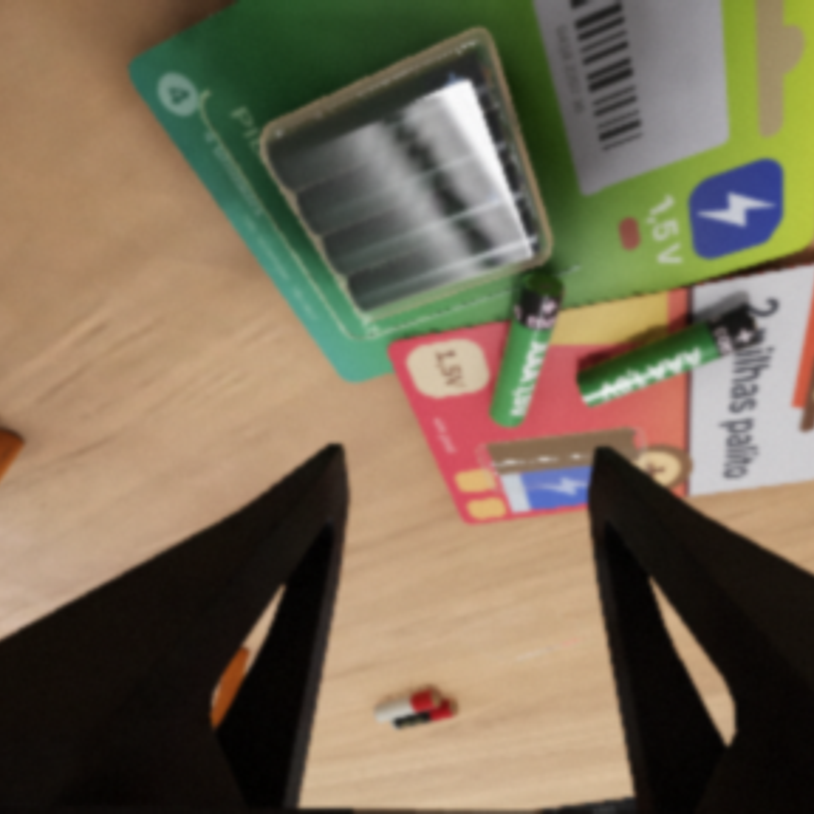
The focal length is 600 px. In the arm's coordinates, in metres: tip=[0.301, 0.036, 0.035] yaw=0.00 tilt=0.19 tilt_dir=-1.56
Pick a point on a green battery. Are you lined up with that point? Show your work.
Green battery: at (529, 312)
Spot straight below the gripper: (468, 330)
Gap right in the picture ~ 0.014 m
Gap up in the picture ~ 0.012 m
Picture right, in the arm's axes = (cos(yaw), sin(yaw)) = (cos(0.00), sin(0.00)) = (1.000, 0.000)
Picture up, in the arm's axes = (-sin(yaw), cos(yaw)) = (0.000, 1.000)
Move = gap right * picture right + gap up * picture up = 0.014 * (1.000, 0.000) + 0.012 * (0.000, 1.000) = (0.014, 0.012) m
Target = tip + move = (0.301, 0.036) + (0.014, 0.012) = (0.315, 0.048) m
Length of the move = sqrt(0.014**2 + 0.012**2) = 0.018 m
Lined up (within 0.02 m)? 0.018 < 0.02, so yes
